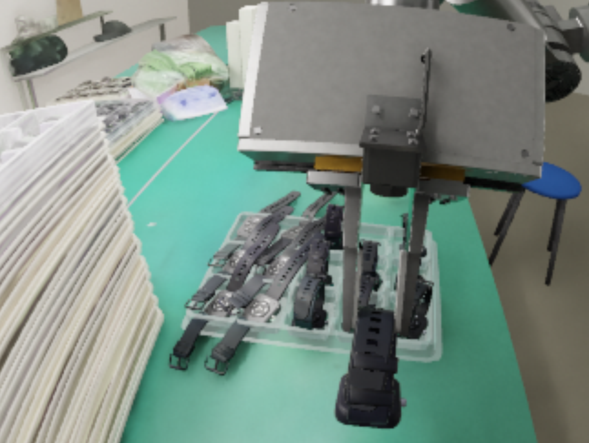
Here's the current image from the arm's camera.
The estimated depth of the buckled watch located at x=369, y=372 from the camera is 0.203 metres.
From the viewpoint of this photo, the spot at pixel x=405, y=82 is 0.204 metres away.
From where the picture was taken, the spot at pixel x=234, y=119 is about 1.102 metres away.
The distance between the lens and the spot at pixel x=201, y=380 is 0.449 metres.
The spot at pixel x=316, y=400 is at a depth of 0.421 metres.
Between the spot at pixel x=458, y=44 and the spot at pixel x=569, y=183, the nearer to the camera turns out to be the spot at pixel x=458, y=44.
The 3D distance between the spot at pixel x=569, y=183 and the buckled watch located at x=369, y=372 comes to 1.672 metres.
